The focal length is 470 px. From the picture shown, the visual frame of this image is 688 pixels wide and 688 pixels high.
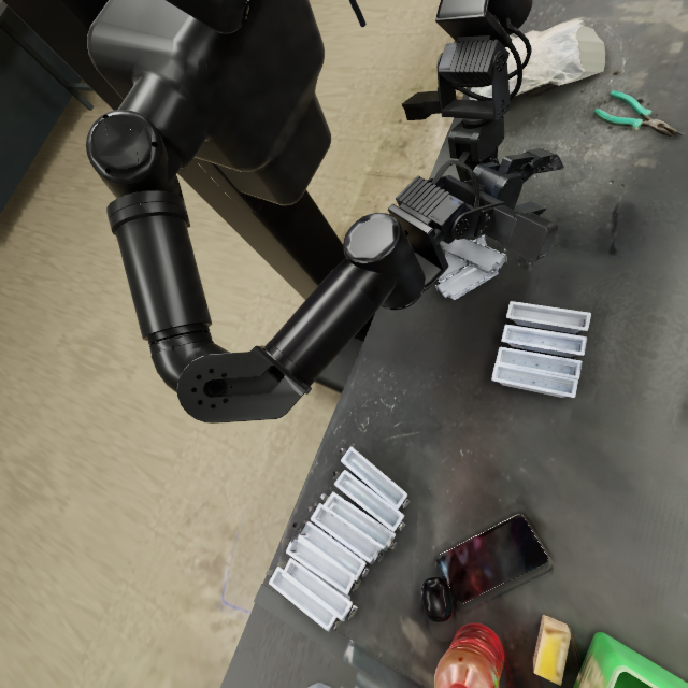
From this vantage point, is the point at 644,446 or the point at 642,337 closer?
the point at 644,446

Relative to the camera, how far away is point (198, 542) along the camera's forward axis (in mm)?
1999

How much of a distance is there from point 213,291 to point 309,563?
1841mm

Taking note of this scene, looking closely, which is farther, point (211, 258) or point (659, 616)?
point (211, 258)

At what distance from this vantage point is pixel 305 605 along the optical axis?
0.825 m

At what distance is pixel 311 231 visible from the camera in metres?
1.206

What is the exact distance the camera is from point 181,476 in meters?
2.136

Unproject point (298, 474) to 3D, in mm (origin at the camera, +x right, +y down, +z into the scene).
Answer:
(-190, 542, 1944)

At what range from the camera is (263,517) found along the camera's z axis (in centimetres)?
193.4

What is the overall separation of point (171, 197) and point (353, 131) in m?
2.138

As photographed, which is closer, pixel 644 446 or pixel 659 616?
pixel 659 616

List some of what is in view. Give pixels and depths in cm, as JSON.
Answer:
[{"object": "narrow white container", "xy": [388, 495], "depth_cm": 84.6}, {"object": "red water bottle", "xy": [476, 667], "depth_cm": 56.5}, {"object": "black phone", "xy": [515, 552], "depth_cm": 76.3}]

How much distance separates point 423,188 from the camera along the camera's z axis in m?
0.597

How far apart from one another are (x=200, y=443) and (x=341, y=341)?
5.841ft

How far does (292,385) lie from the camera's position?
1.697ft

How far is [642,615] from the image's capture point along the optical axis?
2.261 ft

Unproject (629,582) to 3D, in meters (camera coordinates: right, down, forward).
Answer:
(0.431, 0.360, 0.707)

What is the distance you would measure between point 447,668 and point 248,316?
1.910 meters
